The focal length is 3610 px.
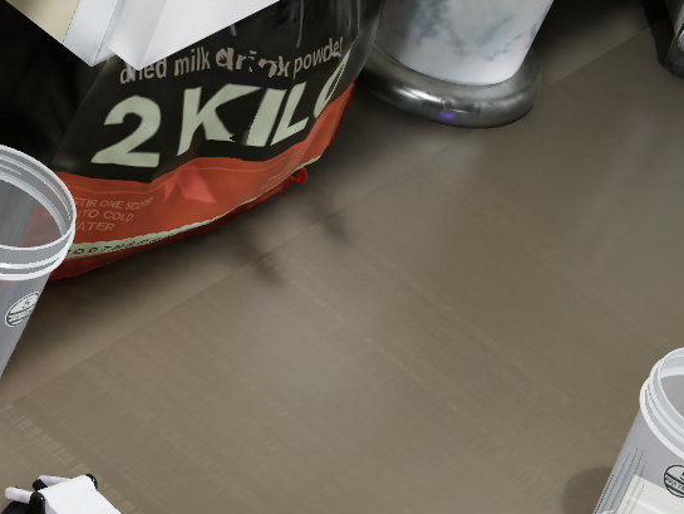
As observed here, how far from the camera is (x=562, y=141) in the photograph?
253.4cm

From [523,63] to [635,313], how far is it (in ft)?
0.783

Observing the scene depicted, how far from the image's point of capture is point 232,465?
214.3cm

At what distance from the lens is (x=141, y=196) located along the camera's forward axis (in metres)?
2.170

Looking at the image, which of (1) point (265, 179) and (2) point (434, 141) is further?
(2) point (434, 141)

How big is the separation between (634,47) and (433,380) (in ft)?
1.572

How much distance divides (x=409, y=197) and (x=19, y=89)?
1.173ft

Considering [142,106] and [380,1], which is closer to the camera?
[142,106]

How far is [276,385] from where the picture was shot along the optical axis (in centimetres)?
221.5

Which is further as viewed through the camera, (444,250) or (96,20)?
(444,250)

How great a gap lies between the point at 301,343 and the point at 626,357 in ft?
0.785

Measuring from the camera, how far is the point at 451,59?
2.482 m

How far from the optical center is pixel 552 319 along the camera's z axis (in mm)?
2369

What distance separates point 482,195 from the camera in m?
2.448

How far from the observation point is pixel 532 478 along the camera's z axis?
2.235 meters

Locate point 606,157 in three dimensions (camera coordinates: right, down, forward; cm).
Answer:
(18.6, -7.0, 253.8)

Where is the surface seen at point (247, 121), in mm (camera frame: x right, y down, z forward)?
(-57, -82, 2193)

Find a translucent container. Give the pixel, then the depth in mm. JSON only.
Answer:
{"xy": [682, 401], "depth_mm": 2193}
